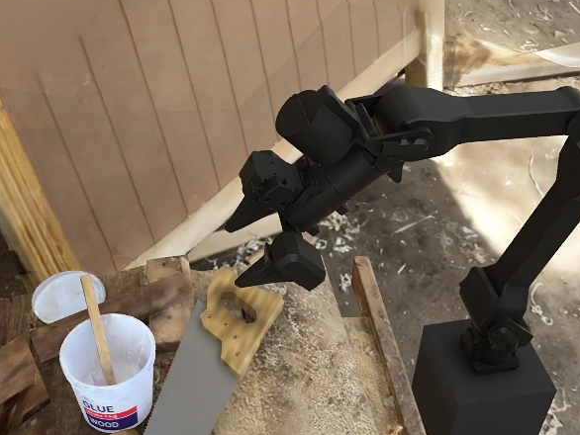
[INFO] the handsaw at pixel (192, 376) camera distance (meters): 1.079
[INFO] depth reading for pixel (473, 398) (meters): 1.110
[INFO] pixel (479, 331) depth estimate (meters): 1.065
